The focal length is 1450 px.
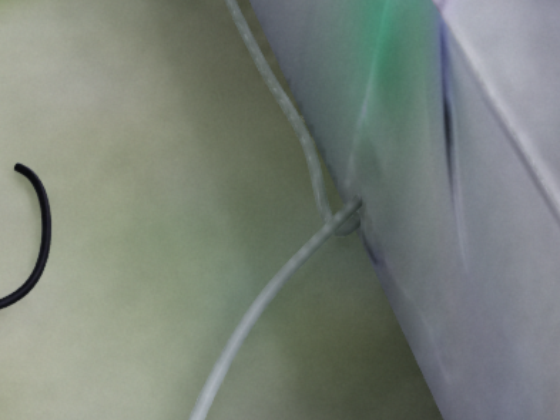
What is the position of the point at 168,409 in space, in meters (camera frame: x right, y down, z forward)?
(-0.044, 0.080, 0.594)

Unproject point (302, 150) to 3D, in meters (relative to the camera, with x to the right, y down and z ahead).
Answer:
(0.012, -0.030, 0.737)

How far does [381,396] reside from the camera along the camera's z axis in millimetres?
614

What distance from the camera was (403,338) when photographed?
643 millimetres

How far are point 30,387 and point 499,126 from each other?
8.44 inches

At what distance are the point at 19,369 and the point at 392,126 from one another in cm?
18.8

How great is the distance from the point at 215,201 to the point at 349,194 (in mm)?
64

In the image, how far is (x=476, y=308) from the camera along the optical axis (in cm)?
56.9

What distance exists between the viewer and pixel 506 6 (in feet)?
1.954

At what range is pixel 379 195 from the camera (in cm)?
66.1

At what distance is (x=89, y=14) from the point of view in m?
0.802

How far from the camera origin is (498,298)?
549 millimetres

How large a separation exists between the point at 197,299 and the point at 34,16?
22.7 centimetres

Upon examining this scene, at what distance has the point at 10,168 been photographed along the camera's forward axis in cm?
69.5

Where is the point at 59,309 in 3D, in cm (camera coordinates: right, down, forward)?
(-9.2, 4.2, 62.9)

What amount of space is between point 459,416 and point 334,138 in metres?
0.178

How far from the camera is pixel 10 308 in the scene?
0.626 meters
